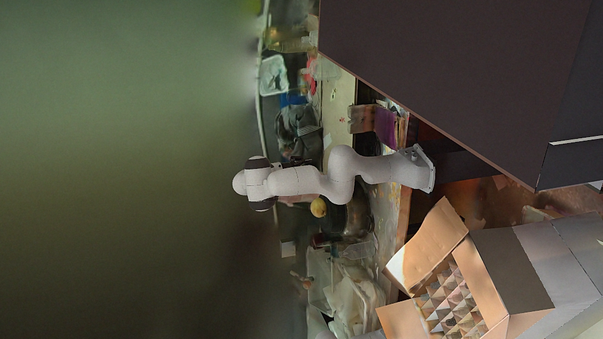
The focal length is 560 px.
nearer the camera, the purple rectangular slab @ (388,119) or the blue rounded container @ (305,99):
The purple rectangular slab
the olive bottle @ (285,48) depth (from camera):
2.80m
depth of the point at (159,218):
3.13m
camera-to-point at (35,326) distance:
3.17m
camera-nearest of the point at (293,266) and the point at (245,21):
The point at (245,21)
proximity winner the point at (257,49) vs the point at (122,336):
The point at (257,49)
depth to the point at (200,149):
3.03m
